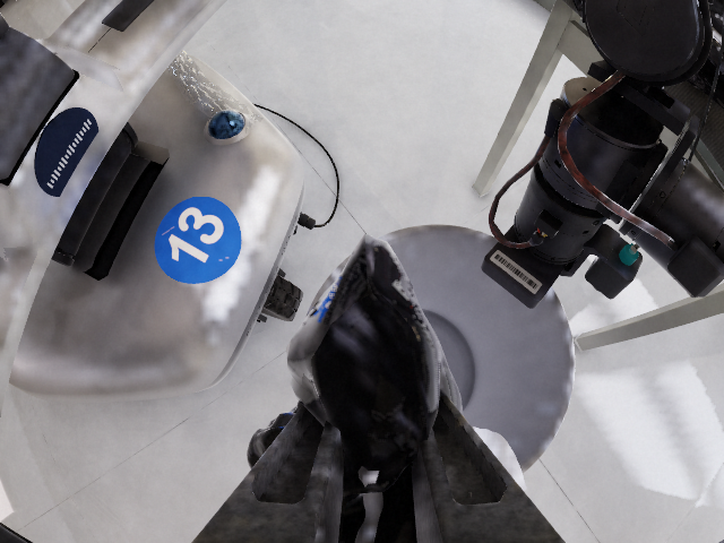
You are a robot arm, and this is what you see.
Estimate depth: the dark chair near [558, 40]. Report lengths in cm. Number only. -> 30.8
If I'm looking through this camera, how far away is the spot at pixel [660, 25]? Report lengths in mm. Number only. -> 89
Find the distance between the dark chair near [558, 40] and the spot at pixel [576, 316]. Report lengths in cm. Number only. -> 46.0
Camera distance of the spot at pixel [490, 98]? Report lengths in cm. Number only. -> 72.6
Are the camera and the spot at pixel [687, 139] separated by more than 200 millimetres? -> No
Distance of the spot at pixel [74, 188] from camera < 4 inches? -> No
